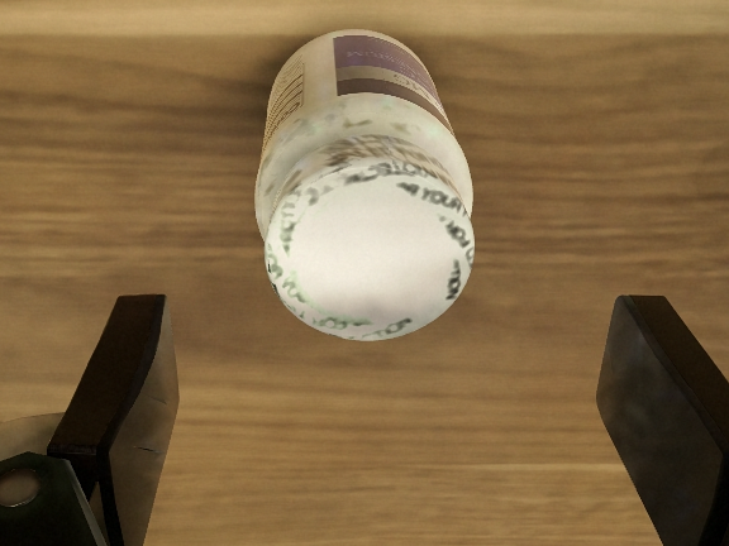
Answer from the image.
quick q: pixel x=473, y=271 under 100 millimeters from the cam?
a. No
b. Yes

a

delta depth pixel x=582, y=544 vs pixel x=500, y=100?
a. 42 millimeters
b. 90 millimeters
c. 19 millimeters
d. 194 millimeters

b

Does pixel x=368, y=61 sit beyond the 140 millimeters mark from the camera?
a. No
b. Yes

b

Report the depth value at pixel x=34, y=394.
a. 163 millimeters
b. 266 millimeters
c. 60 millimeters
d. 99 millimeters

b

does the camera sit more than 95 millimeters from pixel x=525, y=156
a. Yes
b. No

a

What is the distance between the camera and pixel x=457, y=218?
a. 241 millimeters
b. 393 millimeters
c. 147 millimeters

c

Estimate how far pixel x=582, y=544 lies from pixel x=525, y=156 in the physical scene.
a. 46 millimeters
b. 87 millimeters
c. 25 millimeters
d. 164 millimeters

d

